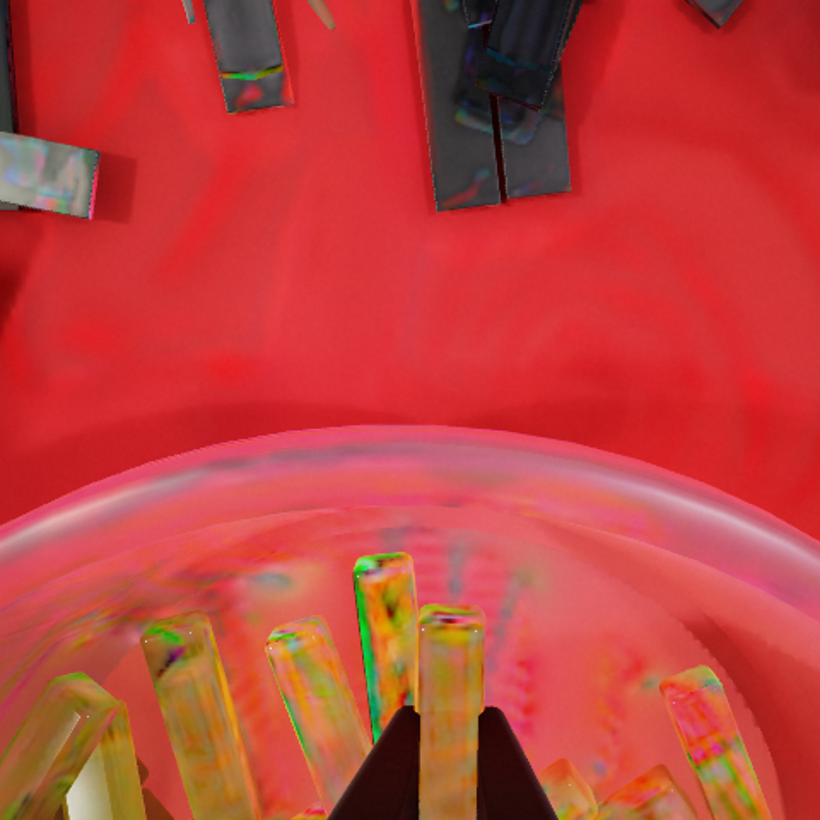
**Question:** left or right of the gripper, the black strip at <533, 43>?
**Answer:** Right

**Question:** On which side, left or right, of the fingers is the translucent block at <714, 769>?
**Answer:** Right

**Question:** Wrist camera view: which way, up or down, to aim the gripper at the dark flat strip at <455, 115>?
**Answer:** Up

**Question:** How far should the fingers shift up or down, in the wrist frame, to be in line with the black strip at <533, 43> in centimetres? No need to be exact.
**Answer:** Up 9 centimetres

**Question:** Looking down the gripper's axis, how far ahead of the tips is the dark flat strip at <455, 115> in centimetres? No need to be exact.
**Answer:** About 4 centimetres

**Question:** How far to go forward till I'm level with the translucent block at <714, 769> in centimetres? No need to be exact.
**Answer:** About 1 centimetre

